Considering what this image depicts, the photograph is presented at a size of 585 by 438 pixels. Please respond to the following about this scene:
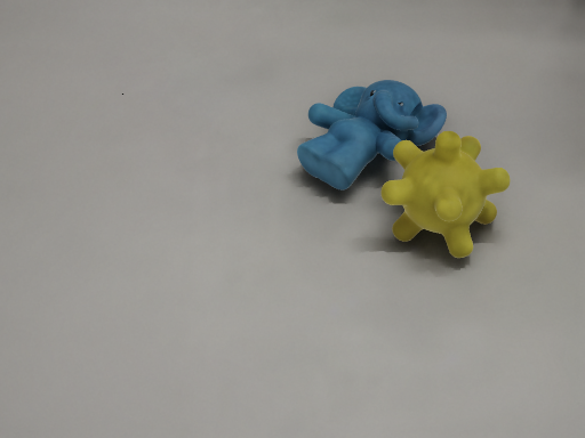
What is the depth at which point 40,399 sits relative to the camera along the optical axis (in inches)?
20.71

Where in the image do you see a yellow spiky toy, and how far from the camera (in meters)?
[439, 193], 0.535 meters

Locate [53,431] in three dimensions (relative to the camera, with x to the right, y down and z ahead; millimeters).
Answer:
(-127, 113, 511)

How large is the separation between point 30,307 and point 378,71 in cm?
29.5

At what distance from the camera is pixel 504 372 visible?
0.504 metres

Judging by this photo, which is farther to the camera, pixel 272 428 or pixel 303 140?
pixel 303 140

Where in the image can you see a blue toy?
(358, 140)

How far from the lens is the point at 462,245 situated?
54.6 cm

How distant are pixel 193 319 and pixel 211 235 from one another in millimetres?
66

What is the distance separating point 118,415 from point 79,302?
0.088 metres

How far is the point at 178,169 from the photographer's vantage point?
645 mm

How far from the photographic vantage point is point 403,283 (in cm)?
55.3

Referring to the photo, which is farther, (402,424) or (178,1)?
(178,1)

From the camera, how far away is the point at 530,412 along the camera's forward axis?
19.11 inches

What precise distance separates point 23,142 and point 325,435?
1.078 feet

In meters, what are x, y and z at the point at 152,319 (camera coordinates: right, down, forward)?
(-0.081, 0.058, 0.556)

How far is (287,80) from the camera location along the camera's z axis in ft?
2.292

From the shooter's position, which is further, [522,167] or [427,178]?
[522,167]

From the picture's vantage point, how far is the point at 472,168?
21.39 inches
